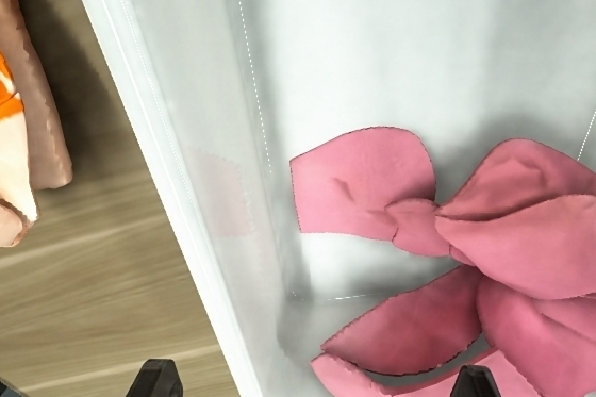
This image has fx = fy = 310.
What lateral and vertical jog brings the TCP onto the line toward pixel (461, 10) (cm)?
Roughly 7.9 cm right and 10.3 cm up.
Measured only along the gripper's pointing direction, how far away from the fingertips is the pink cloth at (531, 260) (cm)?
The pink cloth at (531, 260) is 6.9 cm ahead.
Along the approach axis only, how far from the fingertips to pixel (461, 10) (cm)?
About 13.3 cm.
